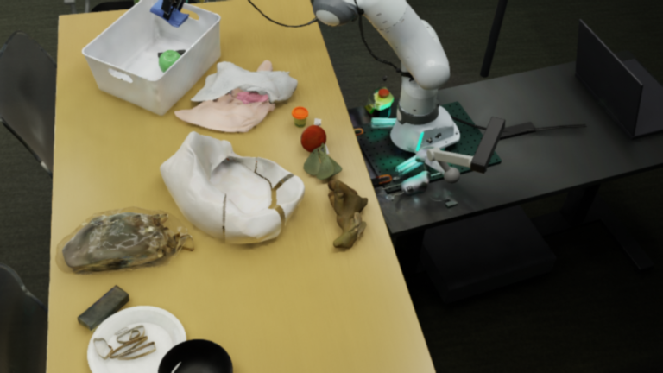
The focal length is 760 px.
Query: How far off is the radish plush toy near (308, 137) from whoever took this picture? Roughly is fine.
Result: It's roughly 2.3 m from the lens.
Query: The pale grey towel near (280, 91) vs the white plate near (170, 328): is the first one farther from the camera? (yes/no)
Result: Yes.
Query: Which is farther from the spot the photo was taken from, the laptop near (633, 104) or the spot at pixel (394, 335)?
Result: The farther one is the laptop near (633, 104).
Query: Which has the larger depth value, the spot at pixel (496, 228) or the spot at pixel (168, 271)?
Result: The spot at pixel (496, 228) is farther.
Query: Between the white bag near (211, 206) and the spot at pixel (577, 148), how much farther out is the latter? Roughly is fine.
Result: 0.5 m.
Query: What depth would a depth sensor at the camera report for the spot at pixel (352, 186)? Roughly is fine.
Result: About 2.2 m from the camera.
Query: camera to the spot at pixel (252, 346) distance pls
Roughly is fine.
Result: About 1.9 m from the camera.
